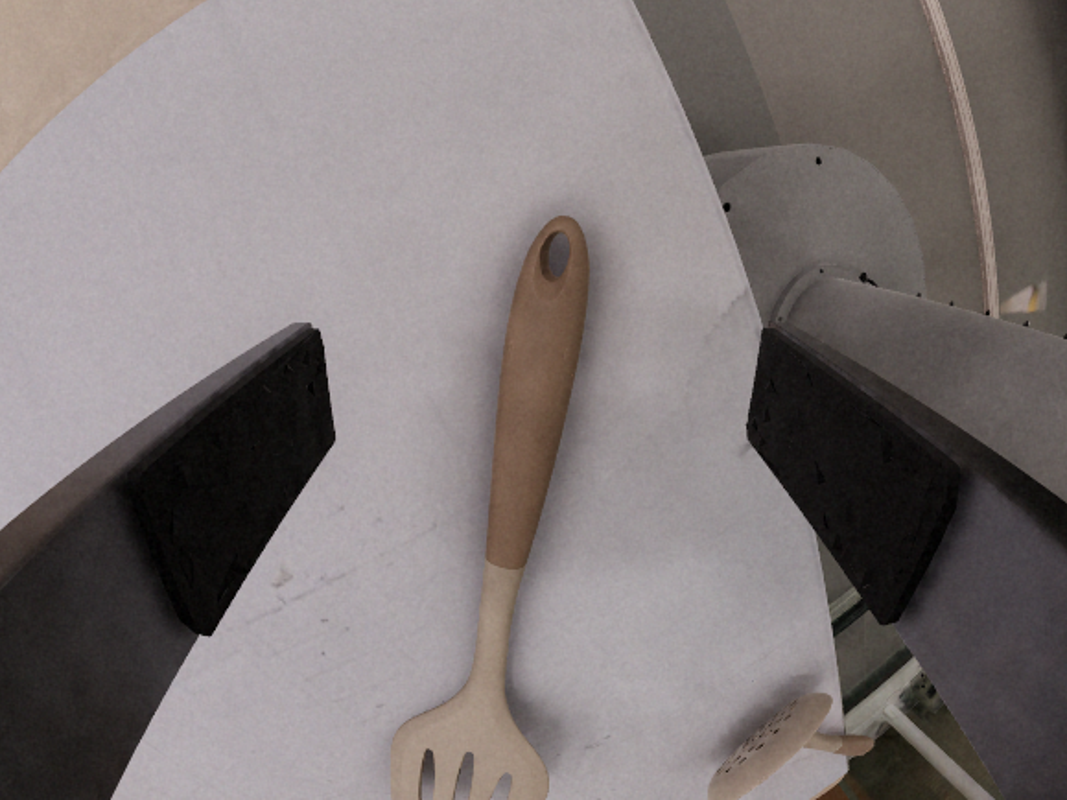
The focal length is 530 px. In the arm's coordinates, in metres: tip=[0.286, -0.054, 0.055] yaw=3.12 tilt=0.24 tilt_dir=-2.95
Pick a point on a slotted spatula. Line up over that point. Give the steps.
Slotted spatula: at (539, 404)
Going straight down, the gripper lands at: (482, 306)
Error right in the picture ≈ 0.014 m
Error up in the picture ≈ -0.026 m
Picture right, in the arm's axes = (cos(yaw), sin(yaw)) = (cos(3.12), sin(3.12)) = (-1.000, 0.022)
Picture up, in the arm's axes = (-sin(yaw), cos(yaw)) = (-0.022, -1.000)
Move = error right × picture right + error up × picture up = 0.014 × (-1.000, 0.022) + (-0.026) × (-0.022, -1.000) = (-0.013, 0.026) m
Target = tip + move = (0.286, -0.054) + (-0.013, 0.026) = (0.273, -0.028) m
Length of the move = √((-0.013)² + 0.026²) = 0.029 m
Lined up to begin with (within 0.02 m)? 0.029 ≥ 0.02, so no
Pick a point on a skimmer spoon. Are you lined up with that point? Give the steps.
Skimmer spoon: at (730, 782)
Going straight down, the gripper lands at: (482, 306)
Error right in the picture ≈ 0.117 m
Error up in the picture ≈ -0.265 m
Picture right, in the arm's axes = (cos(yaw), sin(yaw)) = (cos(3.12), sin(3.12)) = (-1.000, 0.022)
Picture up, in the arm's axes = (-sin(yaw), cos(yaw)) = (-0.022, -1.000)
Move = error right × picture right + error up × picture up = 0.117 × (-1.000, 0.022) + (-0.265) × (-0.022, -1.000) = (-0.111, 0.268) m
Target = tip + move = (0.286, -0.054) + (-0.111, 0.268) = (0.175, 0.214) m
Length of the move = √((-0.111)² + 0.268²) = 0.290 m
Lined up (within 0.02 m)? 0.290 ≥ 0.02, so no
